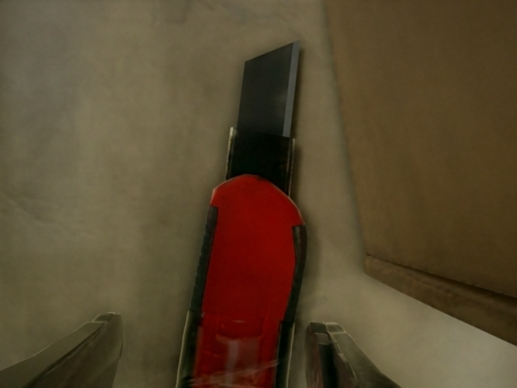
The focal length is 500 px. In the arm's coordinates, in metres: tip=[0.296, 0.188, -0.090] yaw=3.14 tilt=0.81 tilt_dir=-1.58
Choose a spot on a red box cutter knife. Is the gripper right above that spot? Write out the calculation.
Red box cutter knife: pixel (269, 240)
Going straight down, the gripper lands at: (217, 304)
Error right in the picture: about 0.015 m
Error up in the picture: about 0.019 m
Picture right, in the arm's axes = (cos(yaw), sin(yaw)) = (cos(3.14), sin(3.14)) = (-1.000, 0.002)
Picture up, in the arm's axes = (-sin(yaw), cos(yaw)) = (-0.002, -1.000)
Move = error right * picture right + error up * picture up = 0.015 * (-1.000, 0.002) + 0.019 * (-0.002, -1.000) = (-0.015, -0.019) m
Goal = tip + move = (0.296, 0.188) + (-0.015, -0.019) = (0.281, 0.169) m
Distance to move = sqrt((-0.015)^2 + (-0.019)^2) = 0.024 m
Lined up (within 0.02 m)? 0.024 >= 0.02, so no
